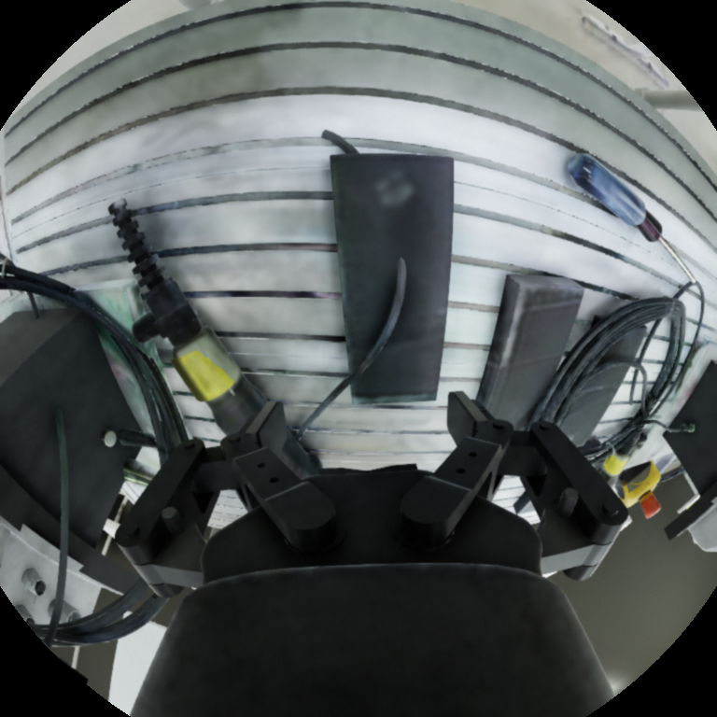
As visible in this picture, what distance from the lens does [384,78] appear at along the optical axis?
100 mm

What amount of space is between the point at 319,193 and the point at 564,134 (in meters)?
0.155

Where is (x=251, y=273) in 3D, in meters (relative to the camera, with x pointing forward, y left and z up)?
(0.163, 0.064, 0.051)

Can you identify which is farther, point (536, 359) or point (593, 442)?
point (593, 442)

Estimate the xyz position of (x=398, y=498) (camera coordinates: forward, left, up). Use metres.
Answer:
(0.071, -0.011, -0.037)

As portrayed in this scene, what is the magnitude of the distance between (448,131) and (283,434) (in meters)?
0.182

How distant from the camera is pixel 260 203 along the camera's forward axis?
0.456 feet

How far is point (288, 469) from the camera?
3.03 inches

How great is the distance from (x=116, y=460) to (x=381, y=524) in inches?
9.45

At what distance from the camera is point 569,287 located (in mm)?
147

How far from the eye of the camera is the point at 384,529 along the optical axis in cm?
6.0

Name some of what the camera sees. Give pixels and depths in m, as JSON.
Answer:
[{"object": "screwdriver", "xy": [598, 188], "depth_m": 0.108}, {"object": "black bar", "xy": [381, 231], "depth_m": 0.133}]

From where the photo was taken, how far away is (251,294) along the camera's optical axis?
0.563 ft

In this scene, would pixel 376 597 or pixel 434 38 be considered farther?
pixel 434 38

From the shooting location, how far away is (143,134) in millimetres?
104

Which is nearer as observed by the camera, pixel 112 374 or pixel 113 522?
pixel 112 374

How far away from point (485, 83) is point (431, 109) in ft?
0.124

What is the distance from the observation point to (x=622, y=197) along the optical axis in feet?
0.348
